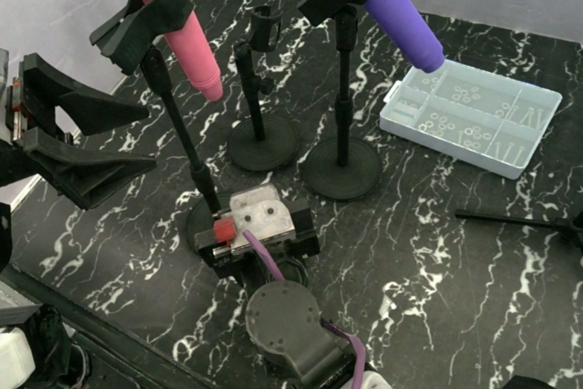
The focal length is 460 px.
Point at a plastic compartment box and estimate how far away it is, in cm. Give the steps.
Position in the image: (507, 108)
Edges: (395, 82), (540, 138)
Size in the image = sqrt((540 - 395)**2 + (138 - 82)**2) = 155 px
Physical size ~ 21.9 cm
Depth = focal length * physical size / size in the image = 460 * 21.9 / 155 = 65.0 cm
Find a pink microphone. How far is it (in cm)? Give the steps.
Position in the image: (193, 55)
Edges: (181, 66), (211, 51)
Size in the image = sqrt((211 - 181)**2 + (66 - 51)**2) = 34 px
Physical size ~ 3.1 cm
Depth = focal length * physical size / size in the image = 460 * 3.1 / 34 = 41.9 cm
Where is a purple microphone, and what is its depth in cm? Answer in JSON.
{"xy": [398, 18], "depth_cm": 41.5}
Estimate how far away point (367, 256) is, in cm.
60.1
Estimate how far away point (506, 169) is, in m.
0.610
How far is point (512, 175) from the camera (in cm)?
61.2
